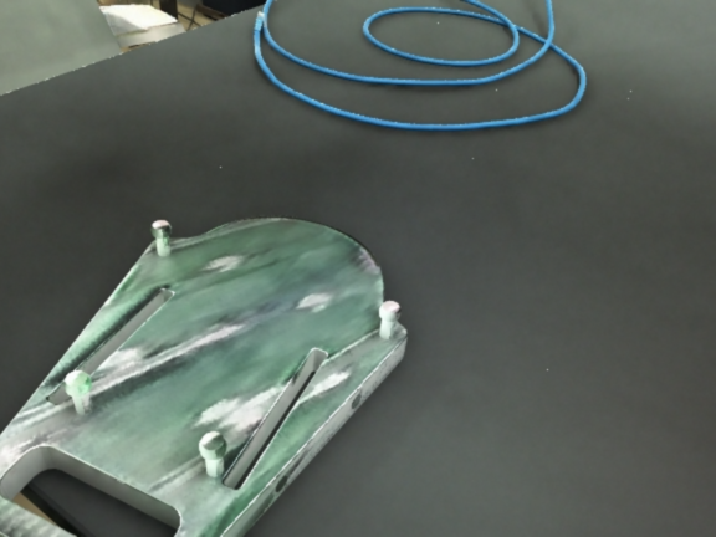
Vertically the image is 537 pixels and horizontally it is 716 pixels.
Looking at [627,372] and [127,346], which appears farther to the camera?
[627,372]

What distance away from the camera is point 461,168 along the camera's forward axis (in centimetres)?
60.1

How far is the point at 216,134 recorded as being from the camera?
608 mm

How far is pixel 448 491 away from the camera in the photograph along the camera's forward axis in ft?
1.117

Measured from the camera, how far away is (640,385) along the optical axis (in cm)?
41.1

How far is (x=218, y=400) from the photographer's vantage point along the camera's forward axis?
34.6cm

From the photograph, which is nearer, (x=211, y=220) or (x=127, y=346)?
(x=127, y=346)

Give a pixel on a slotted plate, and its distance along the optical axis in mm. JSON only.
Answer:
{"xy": [127, 382], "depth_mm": 349}

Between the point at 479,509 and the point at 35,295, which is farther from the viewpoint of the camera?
the point at 35,295

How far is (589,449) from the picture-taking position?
1.214 ft

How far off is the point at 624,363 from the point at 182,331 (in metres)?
0.284

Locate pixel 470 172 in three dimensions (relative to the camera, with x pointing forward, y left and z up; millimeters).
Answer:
(597, -104, 89)

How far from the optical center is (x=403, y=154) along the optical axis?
61.1 cm

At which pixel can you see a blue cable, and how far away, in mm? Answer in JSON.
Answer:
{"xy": [404, 82], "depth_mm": 719}

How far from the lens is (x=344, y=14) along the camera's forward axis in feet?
2.950

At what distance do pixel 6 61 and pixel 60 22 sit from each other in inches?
4.07

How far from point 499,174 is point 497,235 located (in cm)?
9.8

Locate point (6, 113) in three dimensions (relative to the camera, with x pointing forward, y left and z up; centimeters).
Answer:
(60.3, 33.1, 14.6)

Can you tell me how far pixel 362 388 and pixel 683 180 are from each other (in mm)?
427
